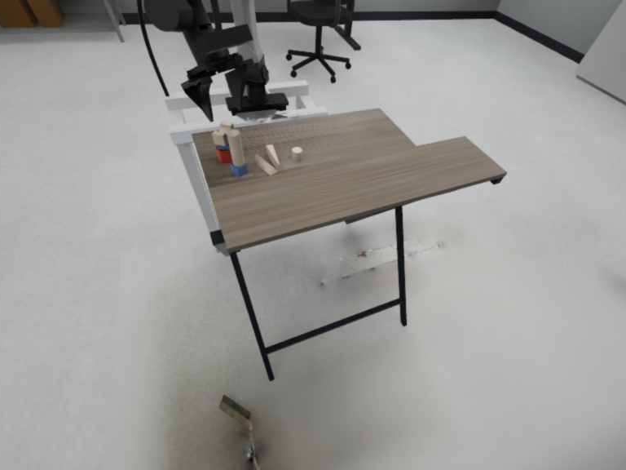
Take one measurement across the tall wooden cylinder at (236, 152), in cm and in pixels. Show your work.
Physical span ≈ 9.3 cm
Endpoints: (232, 129), (239, 166)
Span in pixels = sqrt((239 - 232)^2 + (166 - 129)^2) = 38 px
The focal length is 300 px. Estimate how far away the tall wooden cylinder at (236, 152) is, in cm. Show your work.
Depth = focal length * physical span / span in pixels = 300 * 9.3 / 38 = 73.4 cm
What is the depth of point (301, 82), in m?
1.151
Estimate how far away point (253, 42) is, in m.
0.813
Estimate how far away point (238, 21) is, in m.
0.771
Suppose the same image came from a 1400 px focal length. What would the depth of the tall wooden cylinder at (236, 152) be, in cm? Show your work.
Depth = focal length * physical span / span in pixels = 1400 * 9.3 / 38 = 342.6 cm
